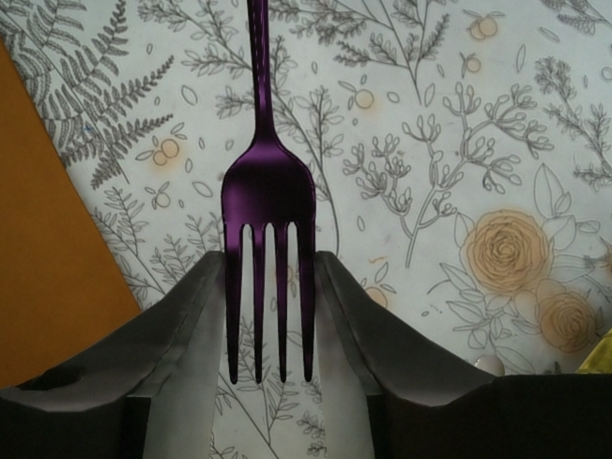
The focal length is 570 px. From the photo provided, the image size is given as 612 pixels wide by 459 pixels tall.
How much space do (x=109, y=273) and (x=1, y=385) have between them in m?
0.066

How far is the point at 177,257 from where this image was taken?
25.9cm

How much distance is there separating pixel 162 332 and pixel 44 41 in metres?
0.228

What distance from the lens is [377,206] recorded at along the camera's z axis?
10.39 inches

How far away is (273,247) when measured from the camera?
0.261 metres

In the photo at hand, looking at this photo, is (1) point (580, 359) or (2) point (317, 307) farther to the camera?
(1) point (580, 359)

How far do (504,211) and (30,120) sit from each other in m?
0.222

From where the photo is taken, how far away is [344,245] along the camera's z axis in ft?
0.859

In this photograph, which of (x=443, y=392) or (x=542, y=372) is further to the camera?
(x=542, y=372)

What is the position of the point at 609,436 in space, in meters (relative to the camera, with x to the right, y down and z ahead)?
(0.017, 0.012, 0.033)

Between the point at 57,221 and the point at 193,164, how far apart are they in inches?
2.59

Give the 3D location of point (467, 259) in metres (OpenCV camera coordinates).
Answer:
(0.074, 0.014, 0.263)

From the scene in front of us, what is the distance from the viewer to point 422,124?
268 millimetres

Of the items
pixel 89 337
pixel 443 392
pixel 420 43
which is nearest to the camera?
pixel 443 392

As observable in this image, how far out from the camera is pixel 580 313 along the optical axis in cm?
26.2

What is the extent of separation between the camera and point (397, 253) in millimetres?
262

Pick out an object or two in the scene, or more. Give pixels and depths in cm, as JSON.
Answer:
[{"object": "dark purple fork", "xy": [286, 180], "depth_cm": 14.5}]

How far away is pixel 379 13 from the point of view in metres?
0.272
